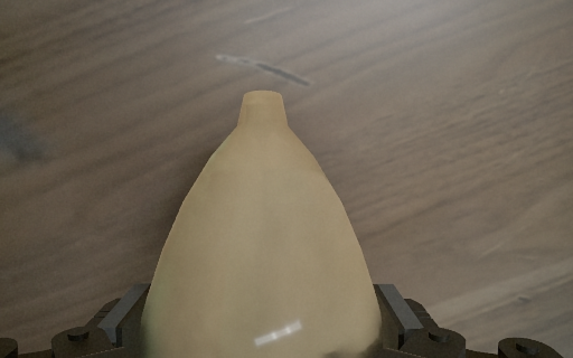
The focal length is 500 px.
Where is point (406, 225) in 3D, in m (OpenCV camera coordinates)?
(0.049, 0.019, 0.207)

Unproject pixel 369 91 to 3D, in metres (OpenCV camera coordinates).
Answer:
(0.033, -0.035, 0.199)

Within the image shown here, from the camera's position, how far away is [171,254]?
133 mm

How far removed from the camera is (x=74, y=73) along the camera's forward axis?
19.8 centimetres

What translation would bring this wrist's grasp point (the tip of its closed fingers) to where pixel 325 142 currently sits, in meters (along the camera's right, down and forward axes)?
(0.022, -0.058, 0.037)

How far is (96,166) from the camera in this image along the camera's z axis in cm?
20.3

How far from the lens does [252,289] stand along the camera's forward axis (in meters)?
0.119

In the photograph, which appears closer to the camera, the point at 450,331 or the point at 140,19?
the point at 450,331

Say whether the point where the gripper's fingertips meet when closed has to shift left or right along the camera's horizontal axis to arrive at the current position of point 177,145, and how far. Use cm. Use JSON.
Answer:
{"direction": "left", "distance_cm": 3.7}

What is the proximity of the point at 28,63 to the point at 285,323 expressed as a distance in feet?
0.498

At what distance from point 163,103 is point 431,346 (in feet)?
0.447

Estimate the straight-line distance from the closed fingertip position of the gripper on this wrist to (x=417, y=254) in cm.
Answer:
7.6

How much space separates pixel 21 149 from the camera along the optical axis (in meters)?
0.202

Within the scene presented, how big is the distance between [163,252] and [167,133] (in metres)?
0.074

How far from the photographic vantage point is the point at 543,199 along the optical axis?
0.205 metres

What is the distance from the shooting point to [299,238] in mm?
126

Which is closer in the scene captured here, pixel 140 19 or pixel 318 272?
pixel 318 272

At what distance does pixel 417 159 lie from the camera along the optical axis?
0.203 metres

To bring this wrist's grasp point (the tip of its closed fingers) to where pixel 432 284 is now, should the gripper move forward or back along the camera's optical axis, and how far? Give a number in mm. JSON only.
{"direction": "forward", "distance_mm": 45}

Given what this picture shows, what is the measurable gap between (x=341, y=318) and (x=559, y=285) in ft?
0.439

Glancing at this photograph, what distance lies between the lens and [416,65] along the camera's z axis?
19.8cm

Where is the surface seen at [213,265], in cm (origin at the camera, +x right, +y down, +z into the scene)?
(-1.8, 2.1, 12.3)

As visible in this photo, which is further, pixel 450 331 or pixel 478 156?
pixel 478 156

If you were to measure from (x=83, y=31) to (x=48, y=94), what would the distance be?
1.12 inches
